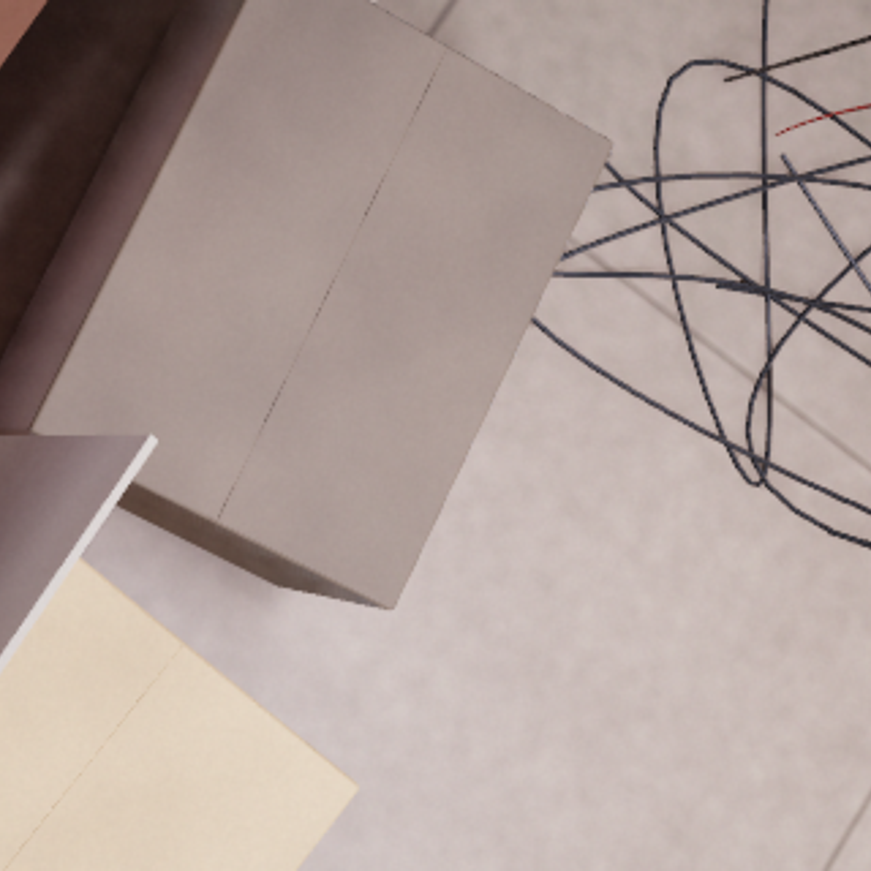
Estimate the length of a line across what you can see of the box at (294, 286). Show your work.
Real size ~ 53.3 cm
Endpoints: (173, 532), (421, 32)
Size in the image = sqrt((421 - 173)**2 + (532 - 32)**2) = 558 px
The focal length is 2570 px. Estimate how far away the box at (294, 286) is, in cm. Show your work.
Distance = focal length * real size / size in the image = 2570 * 53.3 / 558 = 245.5 cm
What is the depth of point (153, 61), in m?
2.734
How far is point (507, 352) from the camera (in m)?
2.430
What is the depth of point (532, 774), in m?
2.886
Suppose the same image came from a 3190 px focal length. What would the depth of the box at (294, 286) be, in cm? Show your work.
Distance = focal length * real size / size in the image = 3190 * 53.3 / 558 = 304.7 cm
